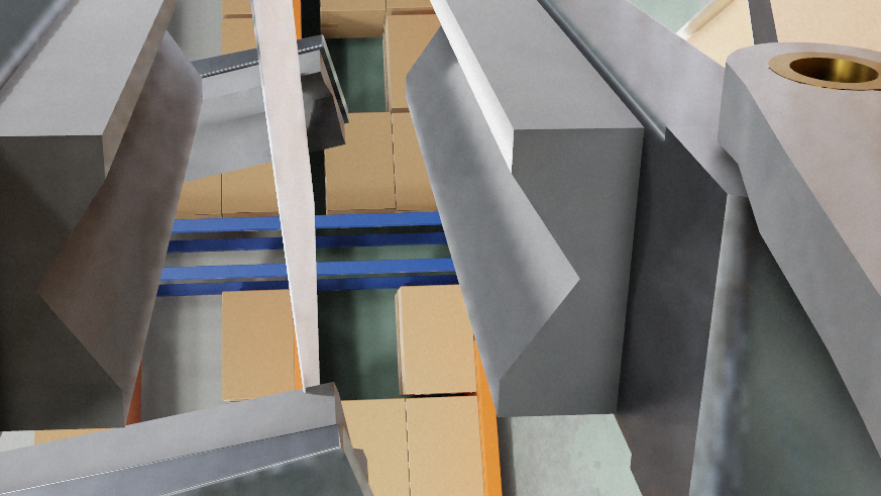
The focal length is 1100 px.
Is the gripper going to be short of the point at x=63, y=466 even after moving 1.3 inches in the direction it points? no
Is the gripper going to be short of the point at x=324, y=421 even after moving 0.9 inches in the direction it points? no
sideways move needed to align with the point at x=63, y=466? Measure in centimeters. 3.5 to the left
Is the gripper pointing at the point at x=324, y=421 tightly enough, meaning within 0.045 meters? no
